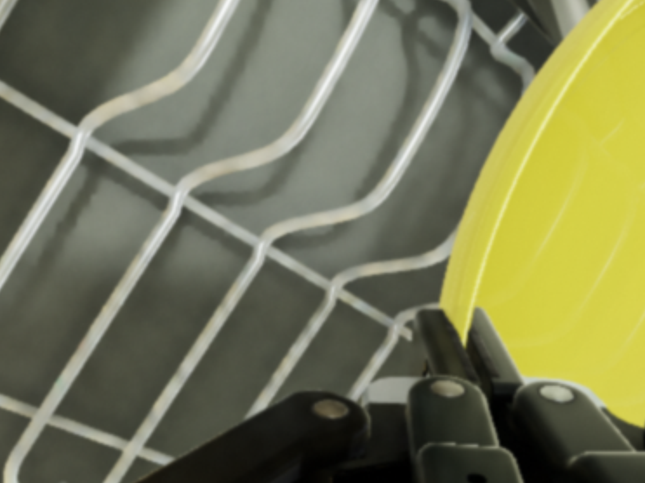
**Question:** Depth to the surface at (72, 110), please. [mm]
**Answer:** 230 millimetres

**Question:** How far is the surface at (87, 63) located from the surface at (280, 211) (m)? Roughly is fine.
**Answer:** 0.08 metres

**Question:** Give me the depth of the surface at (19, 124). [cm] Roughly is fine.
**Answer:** 22 centimetres

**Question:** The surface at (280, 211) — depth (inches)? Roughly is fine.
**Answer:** 11 inches

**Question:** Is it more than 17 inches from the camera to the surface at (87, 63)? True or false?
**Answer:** False

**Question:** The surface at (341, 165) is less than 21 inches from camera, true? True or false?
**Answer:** True

